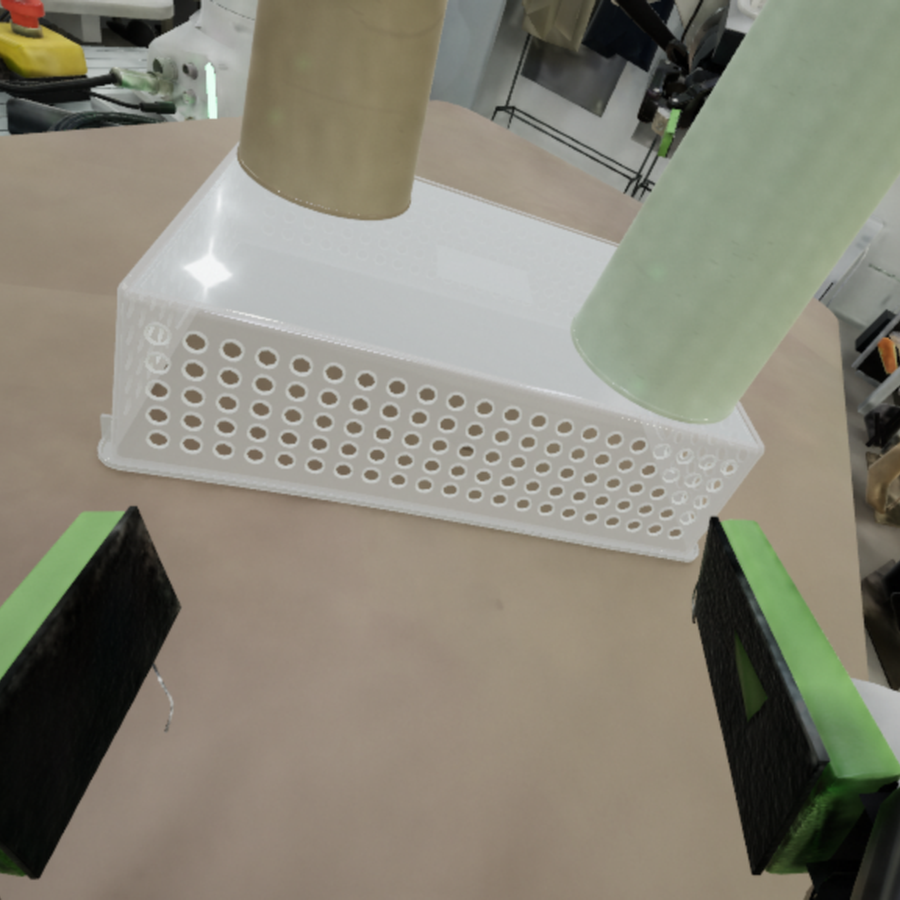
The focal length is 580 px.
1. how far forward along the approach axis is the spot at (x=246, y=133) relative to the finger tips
~22.5 centimetres
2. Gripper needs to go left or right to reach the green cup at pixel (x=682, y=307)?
right
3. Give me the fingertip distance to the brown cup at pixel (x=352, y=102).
~21.8 centimetres
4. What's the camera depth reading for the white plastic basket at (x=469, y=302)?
~26.6 centimetres
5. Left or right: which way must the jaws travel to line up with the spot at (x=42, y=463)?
left
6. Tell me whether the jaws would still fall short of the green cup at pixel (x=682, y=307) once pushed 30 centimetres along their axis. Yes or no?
no
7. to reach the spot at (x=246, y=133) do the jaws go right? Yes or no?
no
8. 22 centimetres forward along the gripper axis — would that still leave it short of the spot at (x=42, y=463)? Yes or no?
no
